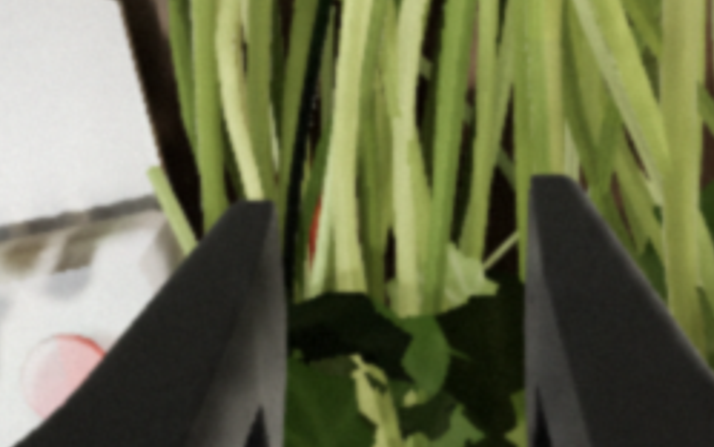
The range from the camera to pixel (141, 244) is 7 in.
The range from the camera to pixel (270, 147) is 7 in.
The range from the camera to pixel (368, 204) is 7 in.
